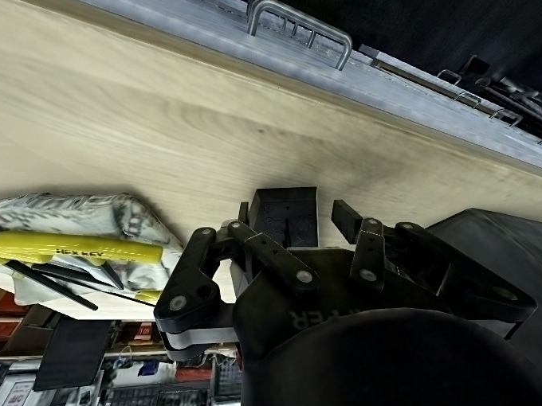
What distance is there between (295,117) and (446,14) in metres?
1.17

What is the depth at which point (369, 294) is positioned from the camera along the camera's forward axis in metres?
0.07

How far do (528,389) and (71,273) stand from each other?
15.68 inches

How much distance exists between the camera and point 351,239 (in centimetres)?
13.9

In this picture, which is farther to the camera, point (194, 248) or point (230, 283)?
point (230, 283)

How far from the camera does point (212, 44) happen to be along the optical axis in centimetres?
12.0

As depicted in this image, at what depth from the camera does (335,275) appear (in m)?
0.08

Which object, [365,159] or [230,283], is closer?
[365,159]

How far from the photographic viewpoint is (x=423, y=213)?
0.23 meters

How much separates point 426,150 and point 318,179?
0.276 ft

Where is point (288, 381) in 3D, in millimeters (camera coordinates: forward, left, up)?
(38, -3, -36)

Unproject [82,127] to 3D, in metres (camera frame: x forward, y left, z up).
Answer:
(0.106, 0.125, 0.050)

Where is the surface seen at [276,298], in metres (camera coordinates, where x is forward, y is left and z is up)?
(0.072, -0.001, -0.037)

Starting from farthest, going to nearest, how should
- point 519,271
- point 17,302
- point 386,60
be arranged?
point 386,60
point 17,302
point 519,271

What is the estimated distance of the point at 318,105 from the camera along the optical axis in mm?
114

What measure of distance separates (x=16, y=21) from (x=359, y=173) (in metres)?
0.22

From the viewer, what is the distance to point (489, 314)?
7.7 centimetres

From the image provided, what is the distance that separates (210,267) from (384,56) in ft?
2.78

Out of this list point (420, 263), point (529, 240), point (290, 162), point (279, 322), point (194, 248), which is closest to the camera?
point (279, 322)

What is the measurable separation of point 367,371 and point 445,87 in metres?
1.05

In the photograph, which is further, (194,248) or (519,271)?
(519,271)

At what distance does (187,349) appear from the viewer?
6.9cm

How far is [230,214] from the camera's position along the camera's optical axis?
192mm
